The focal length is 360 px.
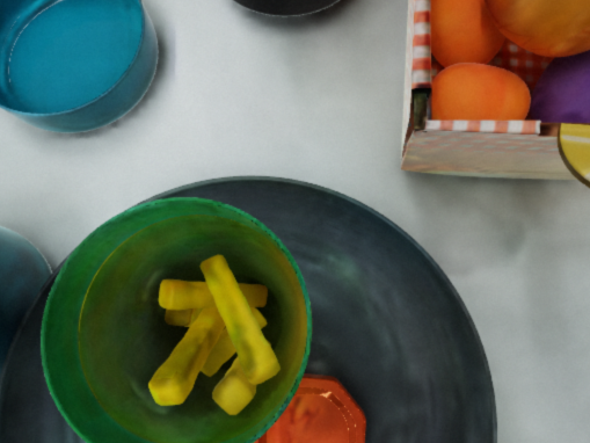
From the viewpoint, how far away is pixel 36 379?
194 mm

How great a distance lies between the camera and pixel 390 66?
0.262 metres

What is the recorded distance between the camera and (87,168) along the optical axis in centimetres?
25.1

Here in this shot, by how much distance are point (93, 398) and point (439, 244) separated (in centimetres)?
19.9

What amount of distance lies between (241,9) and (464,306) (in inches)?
9.81

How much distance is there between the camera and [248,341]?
123 mm

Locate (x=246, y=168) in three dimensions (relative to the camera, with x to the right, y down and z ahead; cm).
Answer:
(-3.1, -3.2, 24.6)

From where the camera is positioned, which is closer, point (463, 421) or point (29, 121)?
point (463, 421)

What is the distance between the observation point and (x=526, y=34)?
0.177m

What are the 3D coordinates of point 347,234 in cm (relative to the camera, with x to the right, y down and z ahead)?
(3.2, 1.0, 21.6)

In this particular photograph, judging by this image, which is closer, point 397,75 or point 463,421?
point 463,421

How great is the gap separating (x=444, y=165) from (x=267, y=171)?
111 millimetres

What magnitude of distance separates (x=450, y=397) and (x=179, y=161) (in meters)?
0.221

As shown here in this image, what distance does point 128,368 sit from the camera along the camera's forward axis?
0.134m

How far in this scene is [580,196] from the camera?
232mm

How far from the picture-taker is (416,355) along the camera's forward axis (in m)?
0.203

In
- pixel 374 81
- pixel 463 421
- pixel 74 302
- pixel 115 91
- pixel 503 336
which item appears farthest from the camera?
pixel 374 81
